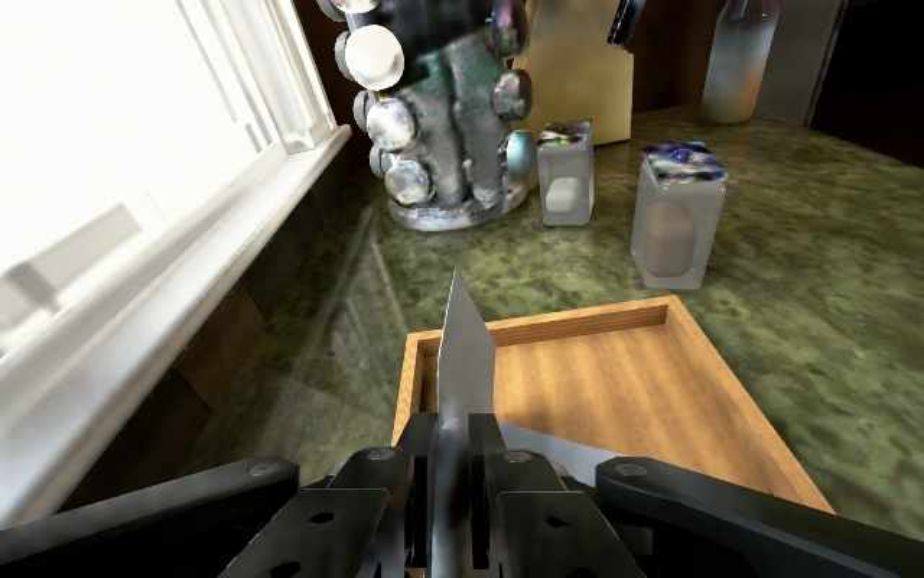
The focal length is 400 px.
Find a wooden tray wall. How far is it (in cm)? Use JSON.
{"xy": [761, 434], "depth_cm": 17.8}
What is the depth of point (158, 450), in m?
0.240
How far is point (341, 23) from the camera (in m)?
0.582
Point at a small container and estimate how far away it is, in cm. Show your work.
Location: (575, 198)
Endpoints: (565, 144), (565, 225)
Size in pixels = 225 - 144 = 81 px
Actual size ~ 7.9 cm
Depth = focal length * actual size / size in pixels = 400 * 7.9 / 81 = 39.0 cm
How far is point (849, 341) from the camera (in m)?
0.237
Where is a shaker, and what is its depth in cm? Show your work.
Location: (676, 255)
Endpoints: (670, 290), (687, 143)
Size in pixels = sqrt((687 - 670)**2 + (290 - 143)**2) = 148 px
Actual size ~ 10.3 cm
Depth = focal length * actual size / size in pixels = 400 * 10.3 / 148 = 27.8 cm
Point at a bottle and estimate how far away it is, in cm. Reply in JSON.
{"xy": [747, 61], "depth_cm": 49.4}
